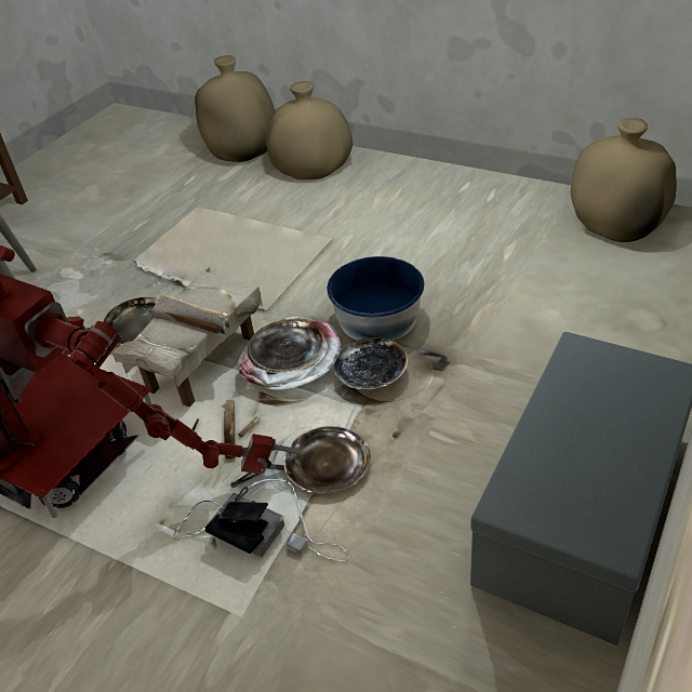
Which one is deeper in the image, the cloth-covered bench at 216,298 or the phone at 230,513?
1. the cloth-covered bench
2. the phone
1. the cloth-covered bench

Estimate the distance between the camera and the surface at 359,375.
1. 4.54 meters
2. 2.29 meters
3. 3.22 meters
3. 3.22 meters

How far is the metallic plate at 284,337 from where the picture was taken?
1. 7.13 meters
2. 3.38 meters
2. 3.38 meters

